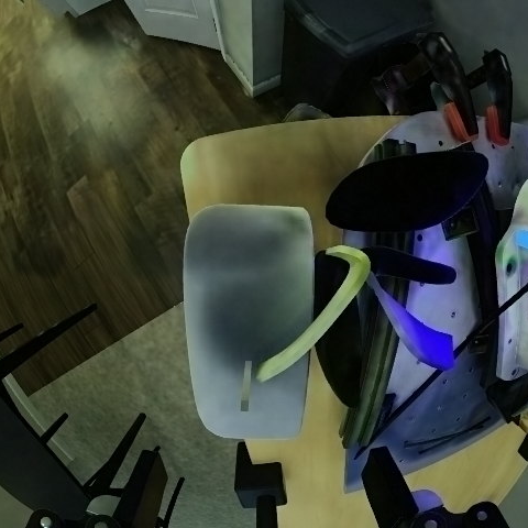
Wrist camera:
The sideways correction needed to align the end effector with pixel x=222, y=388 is 1 in left.
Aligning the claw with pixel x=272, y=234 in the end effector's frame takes 0 in right and 4 in up.
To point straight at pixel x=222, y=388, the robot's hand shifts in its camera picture up.
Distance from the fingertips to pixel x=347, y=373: 2 in.
